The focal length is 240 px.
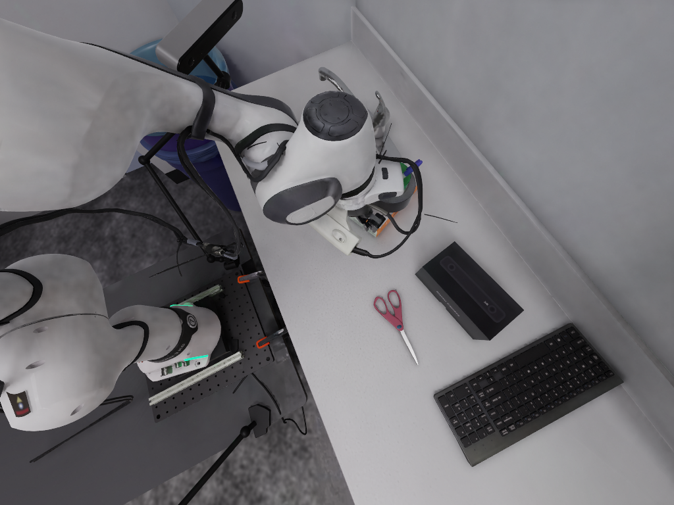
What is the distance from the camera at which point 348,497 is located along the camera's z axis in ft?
3.876

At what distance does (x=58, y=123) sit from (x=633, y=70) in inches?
23.80

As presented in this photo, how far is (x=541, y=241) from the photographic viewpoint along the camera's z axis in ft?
1.800

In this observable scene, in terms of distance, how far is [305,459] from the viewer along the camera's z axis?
1.243 metres

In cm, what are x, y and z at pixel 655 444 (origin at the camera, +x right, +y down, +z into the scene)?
(64.2, 38.6, 48.7)

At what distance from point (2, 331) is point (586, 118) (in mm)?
891

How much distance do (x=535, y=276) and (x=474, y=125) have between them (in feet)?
1.328

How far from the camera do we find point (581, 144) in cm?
41.0

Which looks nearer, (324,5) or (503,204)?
(503,204)

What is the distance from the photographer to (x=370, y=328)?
0.596 meters

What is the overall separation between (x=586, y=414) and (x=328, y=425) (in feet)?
1.801

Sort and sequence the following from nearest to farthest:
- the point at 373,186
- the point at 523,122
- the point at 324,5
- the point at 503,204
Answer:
the point at 373,186, the point at 523,122, the point at 503,204, the point at 324,5

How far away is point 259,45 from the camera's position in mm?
1079

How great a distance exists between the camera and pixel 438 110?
0.665 meters

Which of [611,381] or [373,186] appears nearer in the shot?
[373,186]

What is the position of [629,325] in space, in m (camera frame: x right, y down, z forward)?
(0.564, 0.140, 0.467)

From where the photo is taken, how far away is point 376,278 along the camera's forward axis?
0.634 meters

